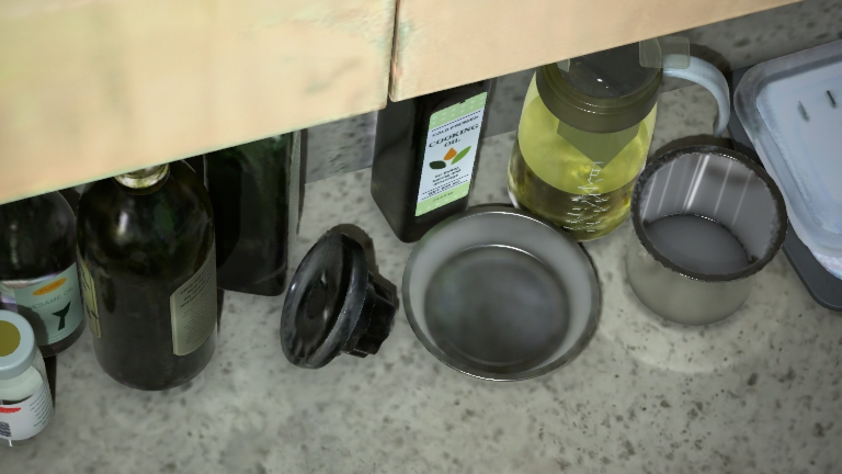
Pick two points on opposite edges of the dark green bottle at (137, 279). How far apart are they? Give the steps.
Real span ≈ 8.3 cm
Opposite edges: (83, 287), (215, 268)
Apparent span = √((215 - 83)² + (287 - 268)²) = 133 px
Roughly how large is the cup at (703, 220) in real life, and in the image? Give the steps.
Real span ≈ 12.3 cm
Opposite edges: (646, 307), (746, 156)
Apparent span = √((746 - 646)² + (307 - 156)²) = 181 px
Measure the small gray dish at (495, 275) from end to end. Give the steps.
Real span ≈ 13.2 cm
Opposite edges: (402, 294), (598, 294)
Apparent span = 598 - 402 = 196 px
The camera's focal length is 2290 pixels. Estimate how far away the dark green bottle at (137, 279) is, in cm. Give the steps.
Distance from the camera = focal length × real span / apparent span = 2290 × 8.3 / 133 = 142.9 cm
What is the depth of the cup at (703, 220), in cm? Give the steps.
Distance from the camera = focal length × real span / apparent span = 2290 × 12.3 / 181 = 155.6 cm
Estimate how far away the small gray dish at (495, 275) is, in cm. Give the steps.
Distance from the camera = focal length × real span / apparent span = 2290 × 13.2 / 196 = 154.2 cm
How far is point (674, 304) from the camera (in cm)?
154.4
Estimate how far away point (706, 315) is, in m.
1.552
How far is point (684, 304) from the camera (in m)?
1.540
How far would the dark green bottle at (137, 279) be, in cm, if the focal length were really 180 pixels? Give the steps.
Distance from the camera = focal length × real span / apparent span = 180 × 8.3 / 133 = 11.2 cm
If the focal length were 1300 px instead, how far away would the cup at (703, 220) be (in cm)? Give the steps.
Distance from the camera = focal length × real span / apparent span = 1300 × 12.3 / 181 = 88.3 cm
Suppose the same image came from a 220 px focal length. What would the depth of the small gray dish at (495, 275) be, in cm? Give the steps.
Distance from the camera = focal length × real span / apparent span = 220 × 13.2 / 196 = 14.8 cm
